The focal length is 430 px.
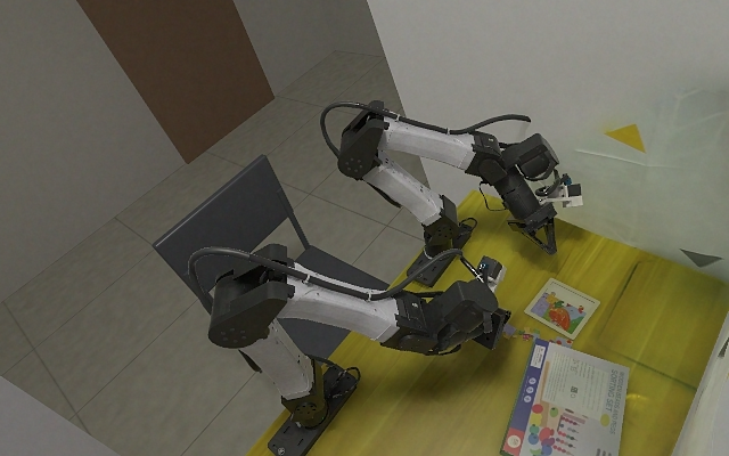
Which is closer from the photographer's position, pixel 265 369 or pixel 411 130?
pixel 265 369

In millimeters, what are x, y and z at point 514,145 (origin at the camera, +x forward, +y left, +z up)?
(841, -291, 160)

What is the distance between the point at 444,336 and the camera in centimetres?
66.2

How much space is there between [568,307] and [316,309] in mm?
579

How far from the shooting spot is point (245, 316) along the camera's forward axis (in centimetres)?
52.7

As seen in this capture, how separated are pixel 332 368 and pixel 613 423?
510 millimetres

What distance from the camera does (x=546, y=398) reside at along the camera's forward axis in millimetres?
756

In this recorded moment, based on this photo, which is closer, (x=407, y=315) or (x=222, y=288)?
(x=222, y=288)

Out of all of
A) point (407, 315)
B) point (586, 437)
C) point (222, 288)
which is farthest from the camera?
point (586, 437)

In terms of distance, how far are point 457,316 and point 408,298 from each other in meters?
0.077

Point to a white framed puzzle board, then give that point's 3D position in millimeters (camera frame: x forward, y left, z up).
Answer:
[559,286], at (924, -417, -125)

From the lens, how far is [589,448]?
0.690m

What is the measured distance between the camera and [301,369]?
69.3 centimetres

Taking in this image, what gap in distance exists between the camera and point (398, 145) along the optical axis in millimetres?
796

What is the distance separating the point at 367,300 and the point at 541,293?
493mm

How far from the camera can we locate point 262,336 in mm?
579

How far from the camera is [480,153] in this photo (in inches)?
31.25

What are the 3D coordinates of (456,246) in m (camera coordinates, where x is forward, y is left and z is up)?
(1.037, -0.220, -0.045)
